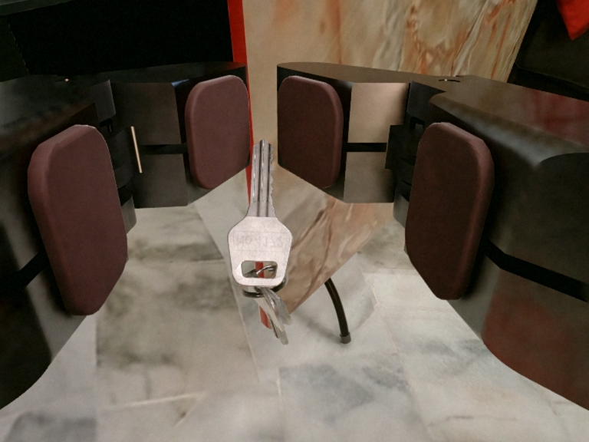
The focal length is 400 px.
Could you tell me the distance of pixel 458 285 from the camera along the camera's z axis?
66mm

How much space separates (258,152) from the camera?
0.140 metres

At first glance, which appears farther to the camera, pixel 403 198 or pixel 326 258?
pixel 326 258

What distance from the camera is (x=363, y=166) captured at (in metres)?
0.108

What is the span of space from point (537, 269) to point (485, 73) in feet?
3.182

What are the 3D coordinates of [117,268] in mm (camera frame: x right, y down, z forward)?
(-34, 9, 76)

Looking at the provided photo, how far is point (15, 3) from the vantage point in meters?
0.733

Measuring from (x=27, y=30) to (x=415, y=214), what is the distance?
95.1 centimetres

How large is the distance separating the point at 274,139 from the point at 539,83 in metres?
1.539

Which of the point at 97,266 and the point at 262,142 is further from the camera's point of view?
the point at 262,142

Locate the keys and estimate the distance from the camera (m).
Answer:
(270, 246), 0.134 m

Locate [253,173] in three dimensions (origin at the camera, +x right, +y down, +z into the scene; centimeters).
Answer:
(-1.4, -1.7, 13.8)

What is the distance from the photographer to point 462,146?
62 mm

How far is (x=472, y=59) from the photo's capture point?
77.8 centimetres

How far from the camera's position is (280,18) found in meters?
0.357

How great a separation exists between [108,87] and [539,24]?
1746 mm

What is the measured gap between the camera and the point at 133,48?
3.079 ft

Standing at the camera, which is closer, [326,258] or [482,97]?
[482,97]
